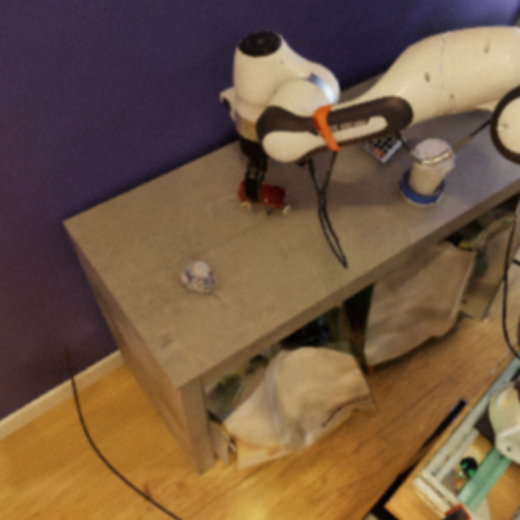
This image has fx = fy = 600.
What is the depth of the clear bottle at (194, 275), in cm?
120.0
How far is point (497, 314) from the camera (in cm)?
215.1
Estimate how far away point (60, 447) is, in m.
1.768
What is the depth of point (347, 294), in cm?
130.5
